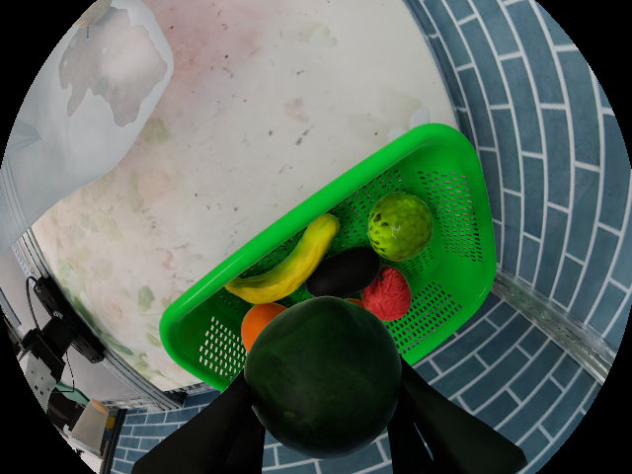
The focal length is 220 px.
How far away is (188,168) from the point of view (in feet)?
0.677

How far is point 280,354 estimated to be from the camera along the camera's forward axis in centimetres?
6.1

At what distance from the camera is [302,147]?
0.226 metres

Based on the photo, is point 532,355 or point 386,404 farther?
point 532,355

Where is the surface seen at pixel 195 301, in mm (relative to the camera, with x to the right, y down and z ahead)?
(-96, 51, 153)

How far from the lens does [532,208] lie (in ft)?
0.665

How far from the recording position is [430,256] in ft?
1.021

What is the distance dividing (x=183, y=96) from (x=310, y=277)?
0.817 feet

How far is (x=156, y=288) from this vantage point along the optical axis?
243 millimetres

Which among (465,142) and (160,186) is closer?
(465,142)

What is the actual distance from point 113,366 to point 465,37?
2.744ft

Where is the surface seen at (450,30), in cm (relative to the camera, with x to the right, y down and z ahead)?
(18.3, -28.2, 16.7)

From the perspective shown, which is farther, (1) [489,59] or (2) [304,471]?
(2) [304,471]

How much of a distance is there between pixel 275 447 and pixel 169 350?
0.787 ft

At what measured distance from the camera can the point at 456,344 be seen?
278 millimetres

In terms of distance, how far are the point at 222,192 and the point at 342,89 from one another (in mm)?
175

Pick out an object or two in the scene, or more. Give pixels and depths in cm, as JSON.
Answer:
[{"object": "green plastic basket", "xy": [190, 323], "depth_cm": 20.5}, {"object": "yellow banana", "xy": [262, 289], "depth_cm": 23.6}, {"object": "light green custard apple", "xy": [397, 237], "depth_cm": 20.8}, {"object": "dark green fruit", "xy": [333, 387], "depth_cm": 5.2}, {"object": "dark avocado", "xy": [334, 276], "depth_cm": 23.1}]

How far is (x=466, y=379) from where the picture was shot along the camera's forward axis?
0.720 feet
